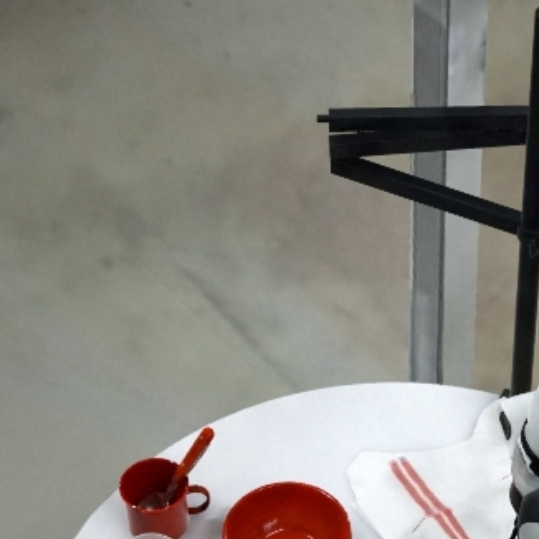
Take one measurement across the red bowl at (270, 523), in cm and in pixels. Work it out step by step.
Physical span ≈ 16.4 cm
Opposite edges: (221, 534), (352, 534)
Span in the image = 352 - 221 = 131 px
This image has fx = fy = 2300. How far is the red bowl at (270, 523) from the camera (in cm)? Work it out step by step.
Distance from the camera = focal length × physical span / span in the image = 2300 × 16.4 / 131 = 287.9 cm
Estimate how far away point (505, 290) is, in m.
4.233
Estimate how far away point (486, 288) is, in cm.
423.6
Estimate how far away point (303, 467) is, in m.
3.046
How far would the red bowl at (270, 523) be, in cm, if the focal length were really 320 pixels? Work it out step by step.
Distance from the camera = focal length × physical span / span in the image = 320 × 16.4 / 131 = 40.1 cm
